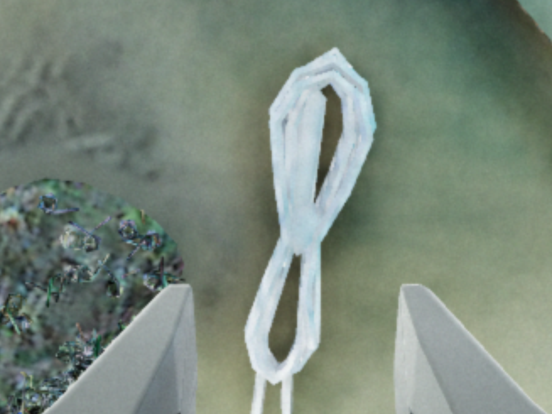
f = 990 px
How far would my fingertips travel in a straight line to get to the white cable at <294, 174>, in metres? 0.035 m
Along the line the hand is pointing, how far ahead of the fingertips does the spot at pixel <134, 17> lie, in metres? 0.046 m
The spot at pixel <134, 17> sits on which side of the fingers, left or right? Left
My fingers vs the spot at pixel <351, 249>: how far apart, left to right, in metres? 0.008 m to the right
By how much should the gripper move forward to bring its tips level with the spot at pixel <351, 249>, in metres? 0.036 m
